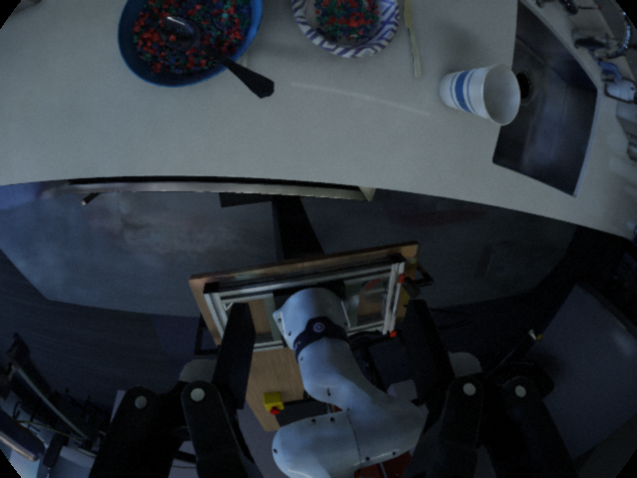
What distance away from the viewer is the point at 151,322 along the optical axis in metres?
1.517

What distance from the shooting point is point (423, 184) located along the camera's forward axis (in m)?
0.432

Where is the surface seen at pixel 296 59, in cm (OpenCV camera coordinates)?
(-3.0, -24.1, 29.5)

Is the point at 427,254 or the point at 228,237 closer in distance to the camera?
the point at 228,237

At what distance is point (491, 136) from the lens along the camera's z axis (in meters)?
0.409

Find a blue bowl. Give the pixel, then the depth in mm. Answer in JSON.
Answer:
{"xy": [136, 61], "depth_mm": 209}

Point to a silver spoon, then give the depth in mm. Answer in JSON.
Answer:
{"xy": [184, 43], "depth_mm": 228}

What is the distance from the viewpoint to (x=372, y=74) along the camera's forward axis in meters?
0.323

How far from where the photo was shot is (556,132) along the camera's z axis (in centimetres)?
61.6

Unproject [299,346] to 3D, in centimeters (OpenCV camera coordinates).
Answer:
(-3.9, 21.2, 49.1)

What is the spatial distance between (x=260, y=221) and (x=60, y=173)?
3.511ft

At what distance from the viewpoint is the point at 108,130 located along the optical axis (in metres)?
0.276

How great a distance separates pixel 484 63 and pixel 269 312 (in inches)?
28.15

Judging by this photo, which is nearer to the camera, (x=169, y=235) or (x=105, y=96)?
(x=105, y=96)

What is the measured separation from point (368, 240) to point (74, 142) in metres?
1.456

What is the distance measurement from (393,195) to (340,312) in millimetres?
1012

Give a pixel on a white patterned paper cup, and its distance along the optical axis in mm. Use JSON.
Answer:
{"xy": [503, 100], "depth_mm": 289}

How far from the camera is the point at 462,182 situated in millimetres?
447

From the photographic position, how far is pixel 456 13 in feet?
0.919

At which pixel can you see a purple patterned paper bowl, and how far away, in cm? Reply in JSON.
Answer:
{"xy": [354, 49], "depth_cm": 27.1}

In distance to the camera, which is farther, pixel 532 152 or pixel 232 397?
pixel 532 152
